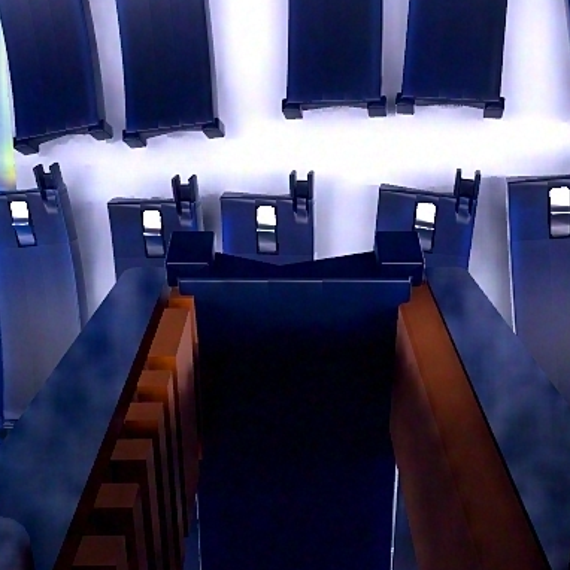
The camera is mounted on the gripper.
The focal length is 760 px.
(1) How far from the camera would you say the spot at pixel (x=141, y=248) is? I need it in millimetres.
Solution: 164 millimetres
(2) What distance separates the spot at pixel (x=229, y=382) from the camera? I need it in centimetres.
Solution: 7 centimetres
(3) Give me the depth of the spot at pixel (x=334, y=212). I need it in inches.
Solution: 6 inches
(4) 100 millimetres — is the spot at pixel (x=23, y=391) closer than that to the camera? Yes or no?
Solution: No
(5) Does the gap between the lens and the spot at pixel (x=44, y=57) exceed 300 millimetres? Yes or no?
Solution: No
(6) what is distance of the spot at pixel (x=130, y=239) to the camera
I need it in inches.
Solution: 6 inches
